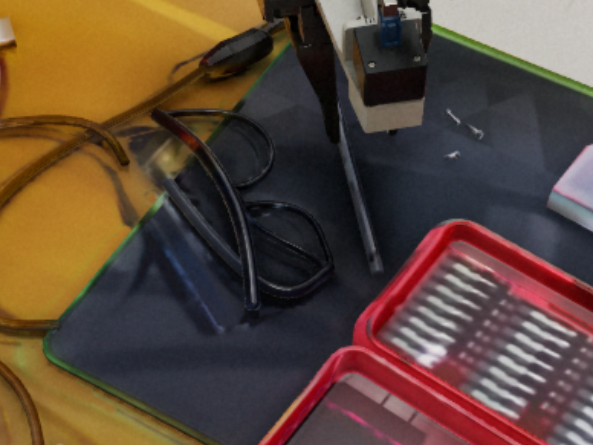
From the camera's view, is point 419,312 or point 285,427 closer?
point 285,427

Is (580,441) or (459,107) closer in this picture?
(580,441)

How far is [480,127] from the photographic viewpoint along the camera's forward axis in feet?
2.383

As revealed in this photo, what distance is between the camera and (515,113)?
0.734 m

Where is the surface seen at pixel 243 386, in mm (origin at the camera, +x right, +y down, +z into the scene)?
(-27, 83, 617)

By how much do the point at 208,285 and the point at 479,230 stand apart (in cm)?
14.8

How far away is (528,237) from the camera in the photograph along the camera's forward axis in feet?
2.219

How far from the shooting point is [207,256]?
0.666 m

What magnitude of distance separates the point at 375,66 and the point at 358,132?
0.561ft

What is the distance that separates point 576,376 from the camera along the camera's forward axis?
61.0 cm

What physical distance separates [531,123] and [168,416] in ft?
0.937

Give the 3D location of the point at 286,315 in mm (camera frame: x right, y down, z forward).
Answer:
(-5, 49, 643)

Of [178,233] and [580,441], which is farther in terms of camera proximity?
[178,233]

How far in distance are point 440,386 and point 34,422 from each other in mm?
199

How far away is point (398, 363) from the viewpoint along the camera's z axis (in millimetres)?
605

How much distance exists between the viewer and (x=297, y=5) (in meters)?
0.616

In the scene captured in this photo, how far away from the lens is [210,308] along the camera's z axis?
0.645 m
